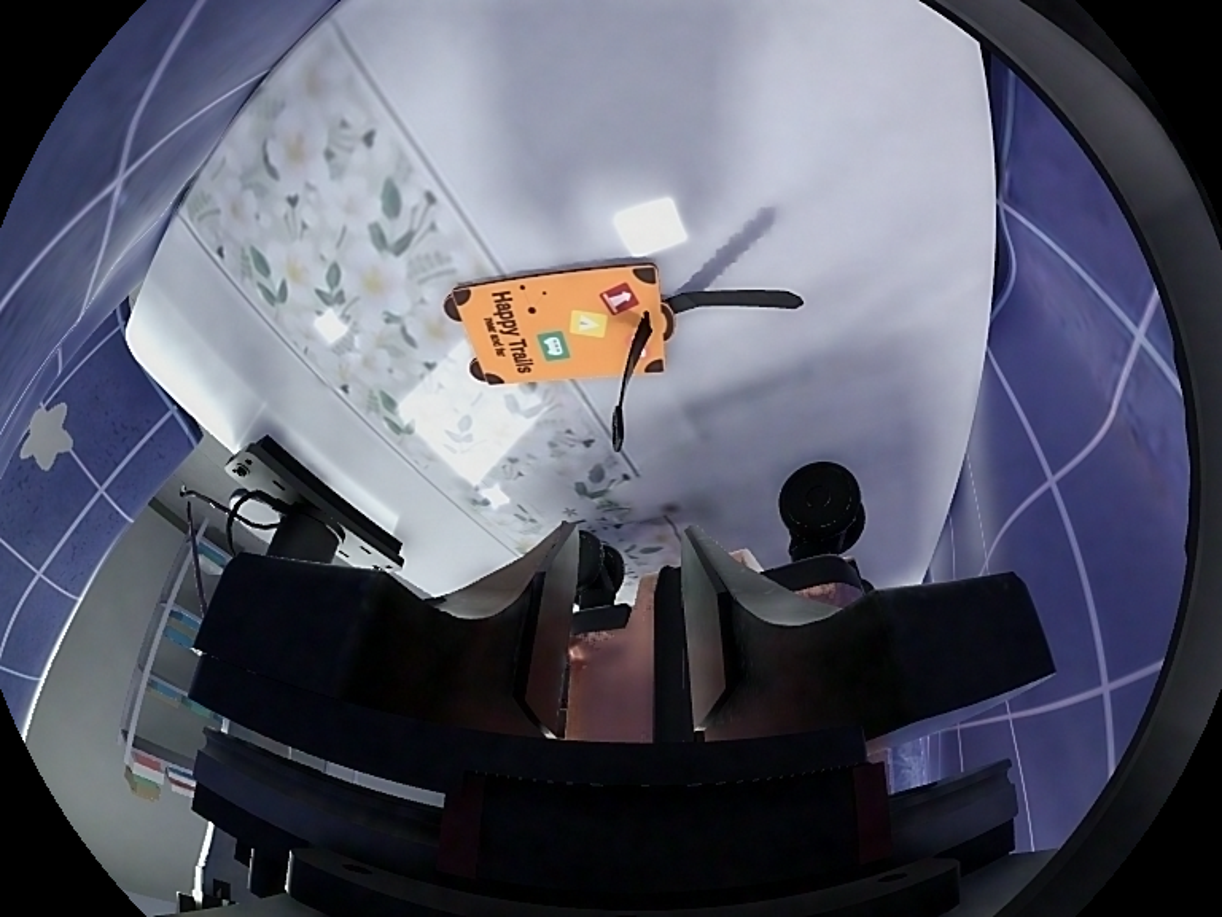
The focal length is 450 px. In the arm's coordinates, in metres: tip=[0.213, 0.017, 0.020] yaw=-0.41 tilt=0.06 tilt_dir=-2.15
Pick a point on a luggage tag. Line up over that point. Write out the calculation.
Luggage tag: pixel (627, 328)
Where the gripper would land: (632, 321)
Gap right in the picture ~ -0.002 m
Gap up in the picture ~ -0.004 m
Picture right, in the arm's axes = (cos(yaw), sin(yaw)) = (cos(-0.41), sin(-0.41)) = (0.917, -0.399)
Picture up, in the arm's axes = (-sin(yaw), cos(yaw)) = (0.399, 0.917)
Move = gap right * picture right + gap up * picture up = -0.002 * (0.917, -0.399) + (-0.004) * (0.399, 0.917) = (-0.003, -0.003) m
Goal = tip + move = (0.213, 0.017) + (-0.003, -0.003) = (0.210, 0.014) m
Distance to move = sqrt((-0.003)**2 + (-0.003)**2) = 0.004 m
Lined up to begin with (within 0.02 m)? 0.004 < 0.02, so yes
